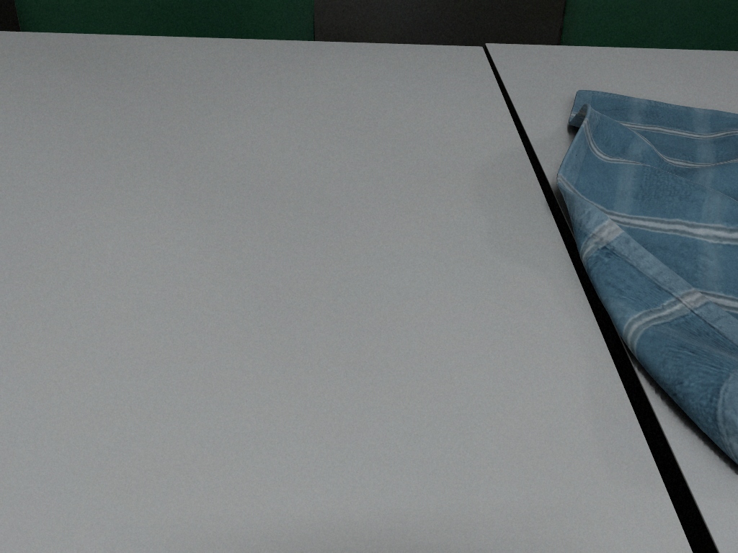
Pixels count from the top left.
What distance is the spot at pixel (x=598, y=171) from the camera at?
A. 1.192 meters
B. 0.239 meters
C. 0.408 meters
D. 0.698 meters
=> C
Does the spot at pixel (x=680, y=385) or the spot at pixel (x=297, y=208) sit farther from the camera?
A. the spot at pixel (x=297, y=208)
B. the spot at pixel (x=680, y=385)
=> A
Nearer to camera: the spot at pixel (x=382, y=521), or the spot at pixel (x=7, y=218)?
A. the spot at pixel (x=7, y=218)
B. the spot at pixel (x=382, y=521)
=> B
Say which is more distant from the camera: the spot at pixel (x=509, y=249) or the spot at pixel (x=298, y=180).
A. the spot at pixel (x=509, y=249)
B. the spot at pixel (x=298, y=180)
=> B
